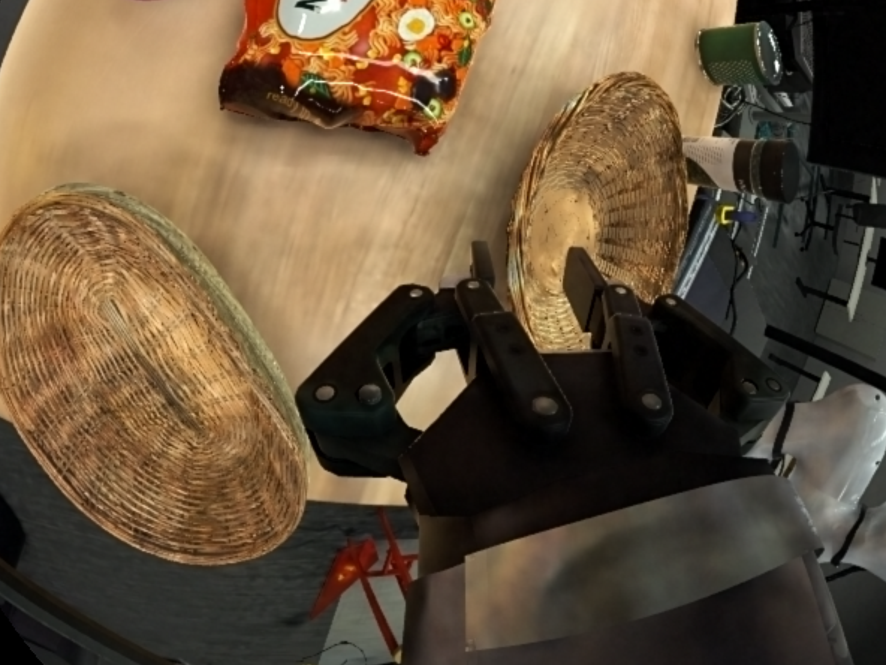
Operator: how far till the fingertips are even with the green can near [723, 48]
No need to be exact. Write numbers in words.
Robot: eight inches
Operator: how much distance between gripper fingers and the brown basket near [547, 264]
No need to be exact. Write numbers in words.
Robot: four inches
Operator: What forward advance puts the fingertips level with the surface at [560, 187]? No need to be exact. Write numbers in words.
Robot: five inches
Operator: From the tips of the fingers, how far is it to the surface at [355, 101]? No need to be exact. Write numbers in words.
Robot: four inches
